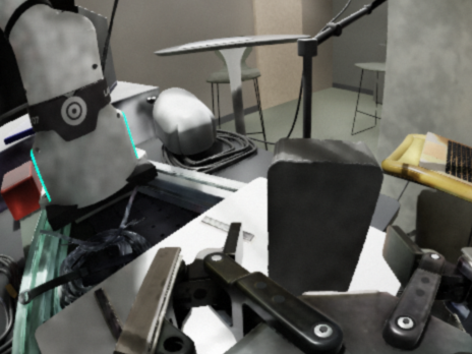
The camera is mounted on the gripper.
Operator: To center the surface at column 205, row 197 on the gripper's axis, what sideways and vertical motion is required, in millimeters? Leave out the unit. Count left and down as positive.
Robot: 108, 35
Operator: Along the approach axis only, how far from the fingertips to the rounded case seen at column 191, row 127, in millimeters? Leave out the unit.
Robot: 326
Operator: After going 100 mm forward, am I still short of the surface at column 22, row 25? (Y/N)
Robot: N
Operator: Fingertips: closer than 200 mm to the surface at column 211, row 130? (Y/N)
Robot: N
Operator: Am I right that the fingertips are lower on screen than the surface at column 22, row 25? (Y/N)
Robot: Y
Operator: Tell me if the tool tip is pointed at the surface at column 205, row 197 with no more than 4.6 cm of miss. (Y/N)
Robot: N
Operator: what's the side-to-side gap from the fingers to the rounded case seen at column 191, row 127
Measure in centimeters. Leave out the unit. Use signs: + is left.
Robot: 17.1
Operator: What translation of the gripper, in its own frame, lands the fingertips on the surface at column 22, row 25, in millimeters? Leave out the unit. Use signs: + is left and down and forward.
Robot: 295, -192, 61
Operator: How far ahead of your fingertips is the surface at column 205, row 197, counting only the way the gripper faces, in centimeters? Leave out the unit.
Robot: 16.1
